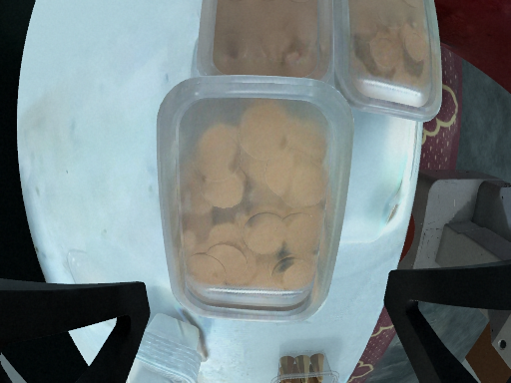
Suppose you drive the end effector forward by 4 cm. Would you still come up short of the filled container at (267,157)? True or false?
false
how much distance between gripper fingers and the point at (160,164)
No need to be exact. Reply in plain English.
The straight-line distance between the gripper tips and the point at (160,164) is 7 cm.
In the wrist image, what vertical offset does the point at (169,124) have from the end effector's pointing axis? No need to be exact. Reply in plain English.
For the arm to point straight at the point at (169,124), its up/down shift in the gripper's own frame is 6 cm up.
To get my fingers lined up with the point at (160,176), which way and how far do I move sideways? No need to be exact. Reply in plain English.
Taken left-right from the claw, the point at (160,176) is located 4 cm to the left.
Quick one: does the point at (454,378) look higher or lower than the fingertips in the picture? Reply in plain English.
The point at (454,378) is lower in the picture.
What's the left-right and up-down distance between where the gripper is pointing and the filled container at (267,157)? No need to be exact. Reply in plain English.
You point straight at the filled container at (267,157) after moving 0 cm to the left and 5 cm up.
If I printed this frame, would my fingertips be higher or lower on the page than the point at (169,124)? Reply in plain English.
The fingertips are lower in the frame.
